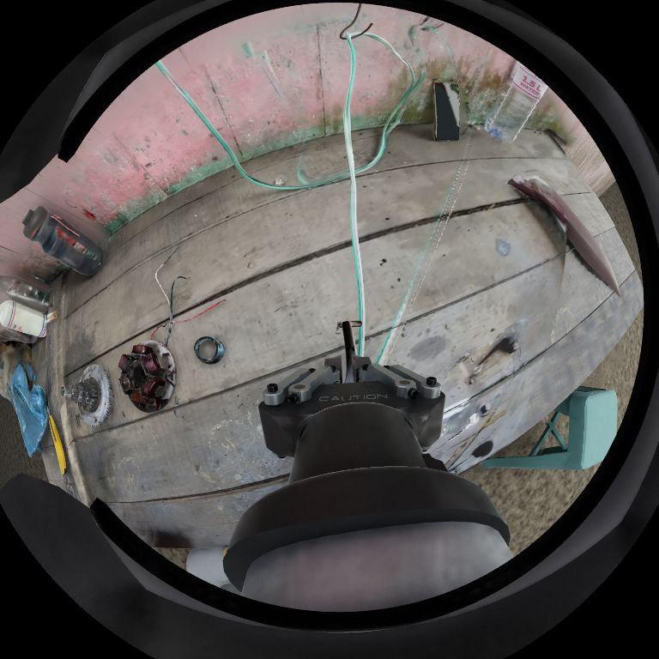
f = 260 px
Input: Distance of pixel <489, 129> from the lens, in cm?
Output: 46.8 centimetres.
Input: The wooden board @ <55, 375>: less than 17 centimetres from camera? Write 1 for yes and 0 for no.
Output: 0
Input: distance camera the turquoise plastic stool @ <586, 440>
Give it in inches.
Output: 15.8 inches.
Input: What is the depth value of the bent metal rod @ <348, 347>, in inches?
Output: 9.2 inches.
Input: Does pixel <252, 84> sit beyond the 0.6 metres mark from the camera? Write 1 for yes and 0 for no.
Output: 0
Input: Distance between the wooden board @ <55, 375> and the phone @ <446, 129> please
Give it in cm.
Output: 105.2 centimetres.
